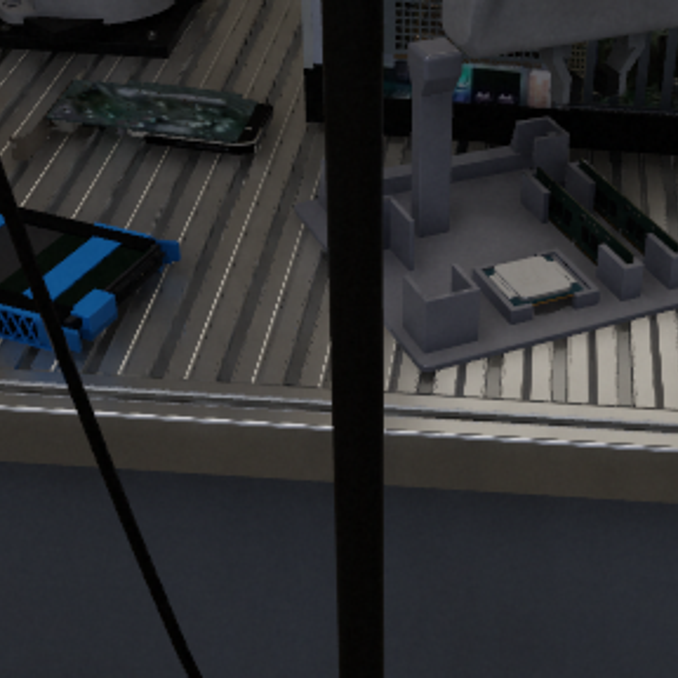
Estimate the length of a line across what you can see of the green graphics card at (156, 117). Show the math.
Real size ≈ 17.5 cm
Opposite edges: (40, 120), (272, 115)
Apparent size = √((272 - 40)² + (120 - 115)²) = 232 px
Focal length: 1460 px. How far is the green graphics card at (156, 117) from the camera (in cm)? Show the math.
Distance from the camera = focal length · real size / apparent size = 1460 · 17.5 / 232 = 110.1 cm
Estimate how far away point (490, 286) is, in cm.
94.3
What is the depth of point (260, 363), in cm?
88.7
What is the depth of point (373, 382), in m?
0.575
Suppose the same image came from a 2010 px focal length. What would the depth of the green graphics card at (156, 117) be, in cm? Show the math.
Distance from the camera = focal length · real size / apparent size = 2010 · 17.5 / 232 = 151.6 cm
